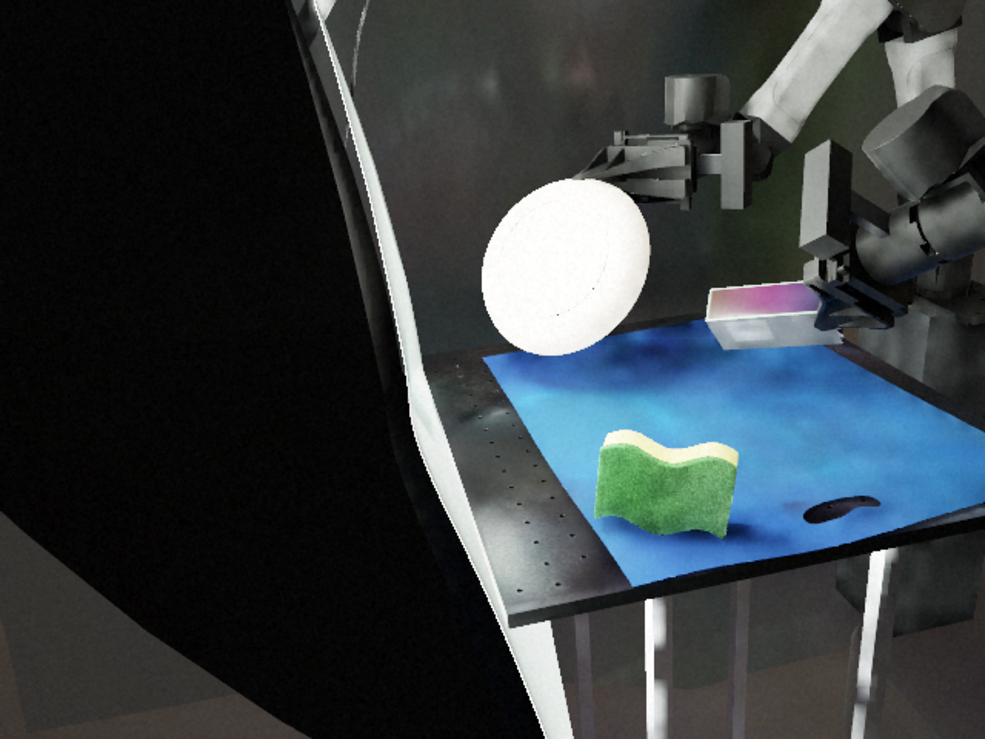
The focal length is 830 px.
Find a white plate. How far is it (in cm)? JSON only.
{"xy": [540, 264], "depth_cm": 87.3}
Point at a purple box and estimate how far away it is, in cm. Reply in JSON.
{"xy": [770, 327], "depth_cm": 80.7}
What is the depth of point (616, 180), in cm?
90.8
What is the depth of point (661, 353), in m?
0.999
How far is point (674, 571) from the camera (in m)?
0.616
